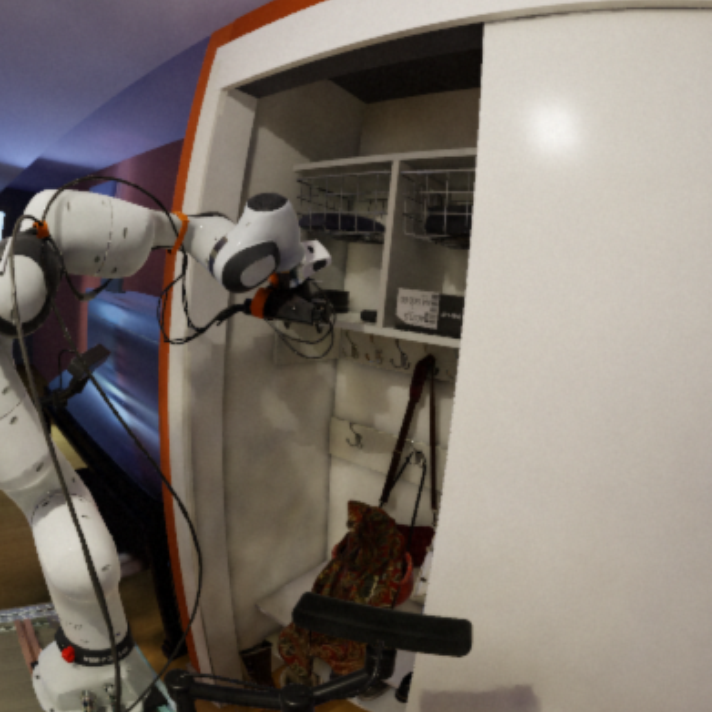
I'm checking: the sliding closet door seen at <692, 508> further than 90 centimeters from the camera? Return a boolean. False
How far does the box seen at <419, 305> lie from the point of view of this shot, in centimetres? 95.6
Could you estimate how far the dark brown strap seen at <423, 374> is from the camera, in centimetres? 124.5
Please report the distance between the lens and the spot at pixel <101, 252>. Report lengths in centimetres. 47.4
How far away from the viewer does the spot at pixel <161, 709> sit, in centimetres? 52.1
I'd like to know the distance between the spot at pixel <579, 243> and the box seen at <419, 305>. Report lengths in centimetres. 49.8
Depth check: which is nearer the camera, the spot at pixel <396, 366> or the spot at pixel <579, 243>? spot at pixel <579, 243>
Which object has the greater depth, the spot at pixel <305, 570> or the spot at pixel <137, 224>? spot at pixel <305, 570>
